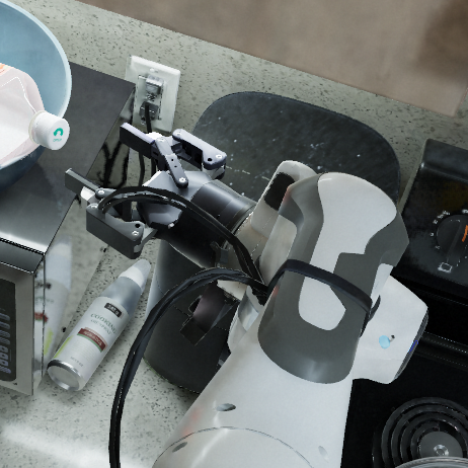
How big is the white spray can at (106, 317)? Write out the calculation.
Physical size ≈ 21.0 cm
Endpoints: (58, 384), (148, 261)
Apparent size = √((148 - 58)² + (384 - 261)²) = 152 px
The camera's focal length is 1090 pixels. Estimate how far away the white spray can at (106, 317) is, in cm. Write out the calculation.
Distance = focal length × physical size / apparent size = 1090 × 21.0 / 152 = 150.6 cm
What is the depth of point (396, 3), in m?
0.866
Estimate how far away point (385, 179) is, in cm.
127.8
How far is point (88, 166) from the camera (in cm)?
124.4
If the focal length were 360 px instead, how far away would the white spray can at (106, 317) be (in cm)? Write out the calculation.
Distance = focal length × physical size / apparent size = 360 × 21.0 / 152 = 49.7 cm
